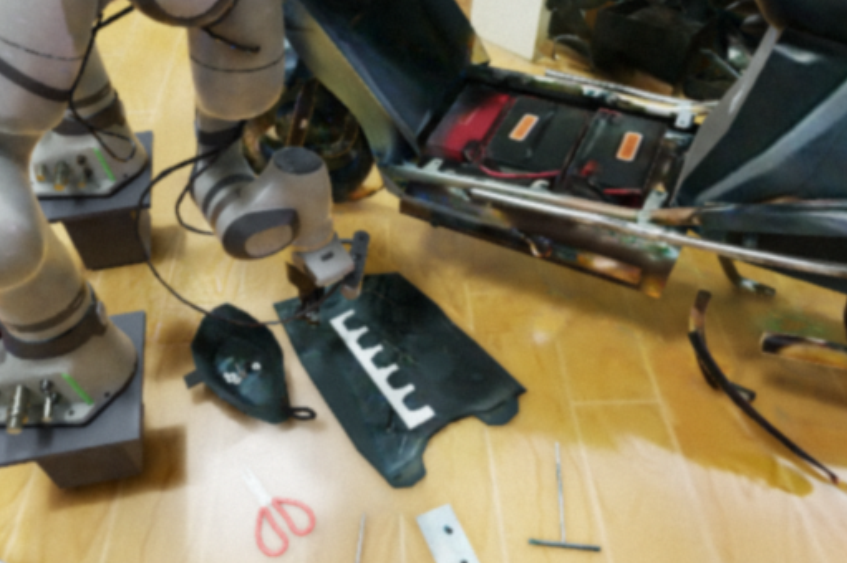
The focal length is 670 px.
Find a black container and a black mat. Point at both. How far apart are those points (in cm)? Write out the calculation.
Black container: at (262, 348), depth ≈ 123.2 cm
Black mat: at (401, 328), depth ≈ 123.8 cm
Gap across the image ≈ 26.0 cm
Depth gap = 123.8 - 123.2 = 0.6 cm
Straight-line distance = √(gap across the image² + depth gap²) = √(26.0² + 0.6²) = 26.0 cm
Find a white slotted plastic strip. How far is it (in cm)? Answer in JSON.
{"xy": [415, 416], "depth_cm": 111.2}
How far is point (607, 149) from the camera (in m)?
1.040
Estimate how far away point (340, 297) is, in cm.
129.6
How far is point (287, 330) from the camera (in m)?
1.251
